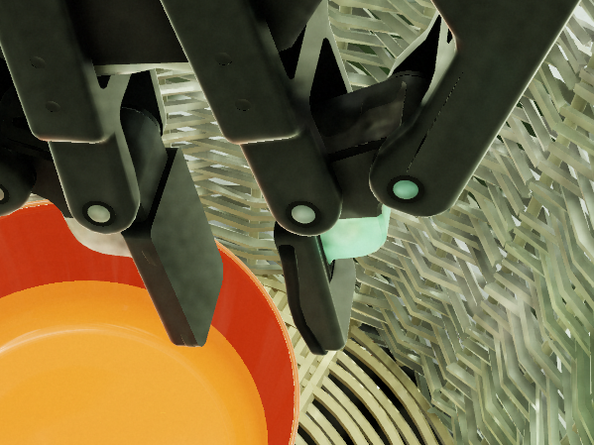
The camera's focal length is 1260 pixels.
Which is farther away in this picture, the spot at (206, 67) or the spot at (370, 369)? Farther: the spot at (370, 369)
How far away does the spot at (488, 10) sit from the point where this was shot? 17.0 centimetres, roughly.
For this image, determine the depth of the spot at (553, 194). 28.4 centimetres.
Tell me if the spot at (46, 172) is farther away than the spot at (449, 91). (yes/no) yes
Looking at this photo, what's the depth of the spot at (576, 79)? Estimated at 26.6 centimetres.
Judging from the image, how far is the spot at (449, 91) from the spot at (553, 194)? Close to 10.8 centimetres.
